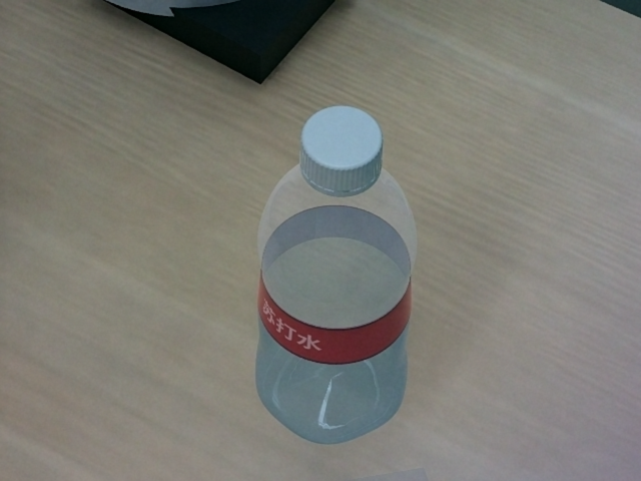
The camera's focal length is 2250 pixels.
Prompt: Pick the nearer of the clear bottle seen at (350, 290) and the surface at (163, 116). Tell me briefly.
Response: Looks like the clear bottle seen at (350, 290).

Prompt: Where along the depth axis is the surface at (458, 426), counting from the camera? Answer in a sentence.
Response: It's roughly 0.947 m from the lens.

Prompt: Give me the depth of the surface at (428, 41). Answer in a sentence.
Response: That's 1.069 m.

